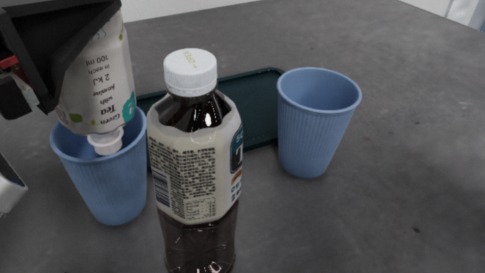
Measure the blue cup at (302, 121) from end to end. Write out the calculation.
True span ≈ 12.1 cm
Endpoints: (281, 165), (329, 69)
Span in pixels = sqrt((329 - 281)^2 + (165 - 69)^2) = 107 px
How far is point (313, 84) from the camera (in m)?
0.383
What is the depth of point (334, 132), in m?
0.331
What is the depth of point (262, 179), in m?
0.384
